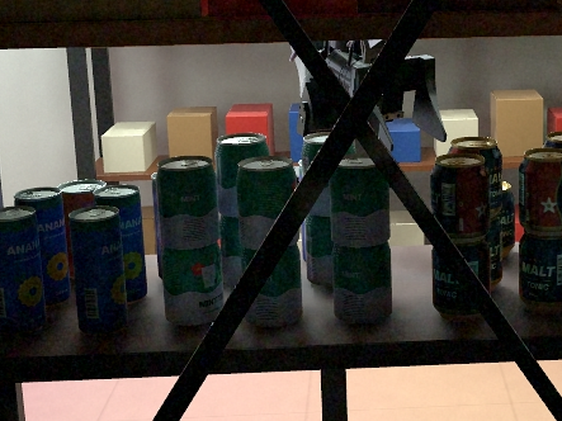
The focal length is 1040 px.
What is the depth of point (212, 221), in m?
1.129
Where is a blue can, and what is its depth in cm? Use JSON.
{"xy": [107, 307], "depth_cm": 110.9}
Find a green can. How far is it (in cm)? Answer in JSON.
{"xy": [199, 216], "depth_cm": 111.5}
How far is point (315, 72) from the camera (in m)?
1.011
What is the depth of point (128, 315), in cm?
117.4
